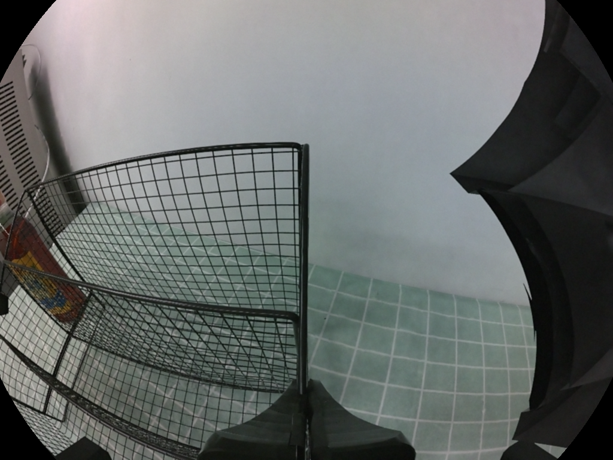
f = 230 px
From the camera's viewpoint, the closer of the spot at pixel (55,162) and the black wire rack @ (302,381) is the black wire rack @ (302,381).
The photo places the spot at pixel (416,398) at a depth of 203 mm.
In this image, the depth of the spot at pixel (376,332) is roughly 279 mm.
Weighing the spot at pixel (305,11) against the spot at pixel (250,373) for camera distance, the nearer is the spot at pixel (305,11).
From the lens, the spot at pixel (427,208) is about 252 mm away.
The spot at pixel (524,276) sits 246 mm from the camera.
